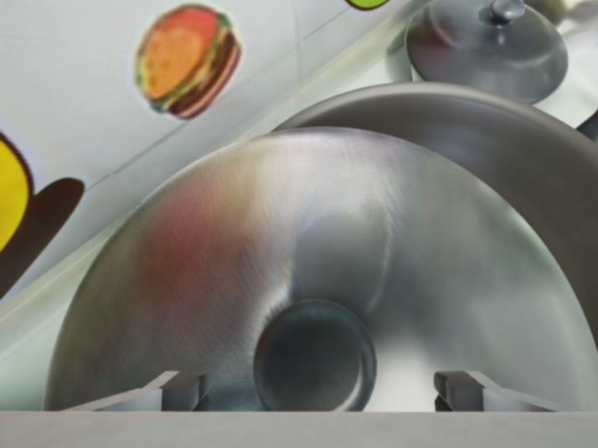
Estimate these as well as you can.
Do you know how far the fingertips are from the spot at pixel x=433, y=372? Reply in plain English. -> The straight-line distance between the gripper tips and the spot at pixel x=433, y=372 is 3 in.
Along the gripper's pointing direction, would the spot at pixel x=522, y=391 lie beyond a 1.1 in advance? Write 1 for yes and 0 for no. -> 1
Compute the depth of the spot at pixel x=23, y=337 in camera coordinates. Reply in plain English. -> In camera coordinates, the spot at pixel x=23, y=337 has a depth of 13 in.
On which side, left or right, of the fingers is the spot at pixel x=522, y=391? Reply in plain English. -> In this image, the spot at pixel x=522, y=391 sits on the gripper's right.
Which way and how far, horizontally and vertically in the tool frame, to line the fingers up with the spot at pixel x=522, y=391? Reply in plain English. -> To line the gripper up with the spot at pixel x=522, y=391 in its own frame, it should move 4 in to the right and 1 in down.
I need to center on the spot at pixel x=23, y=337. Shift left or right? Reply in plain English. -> Horizontally, the spot at pixel x=23, y=337 is offset from the gripper to the left.
